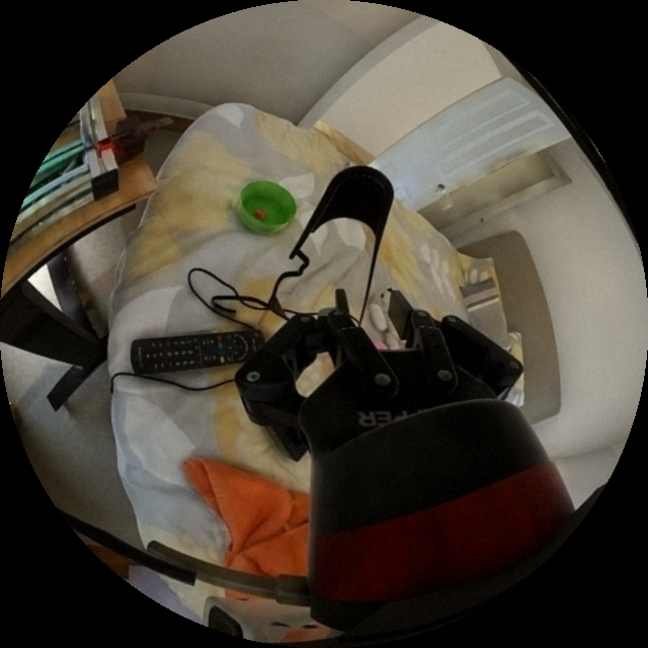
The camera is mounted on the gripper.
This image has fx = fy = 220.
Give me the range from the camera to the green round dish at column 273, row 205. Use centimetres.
44.6 centimetres
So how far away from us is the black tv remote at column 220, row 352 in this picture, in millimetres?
303 millimetres
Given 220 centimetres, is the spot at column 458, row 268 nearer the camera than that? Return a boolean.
True
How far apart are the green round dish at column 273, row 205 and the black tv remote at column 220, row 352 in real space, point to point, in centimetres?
34.3 centimetres
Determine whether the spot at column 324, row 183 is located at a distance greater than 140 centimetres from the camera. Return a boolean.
False
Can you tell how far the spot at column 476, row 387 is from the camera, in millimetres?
75 millimetres
